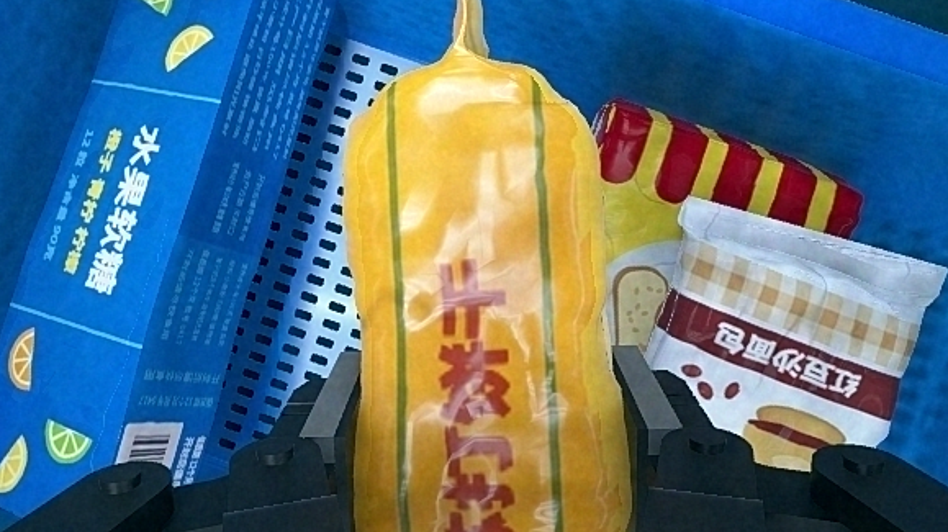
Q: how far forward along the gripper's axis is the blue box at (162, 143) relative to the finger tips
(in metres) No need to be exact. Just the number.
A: 0.13
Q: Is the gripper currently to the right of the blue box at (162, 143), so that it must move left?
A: yes
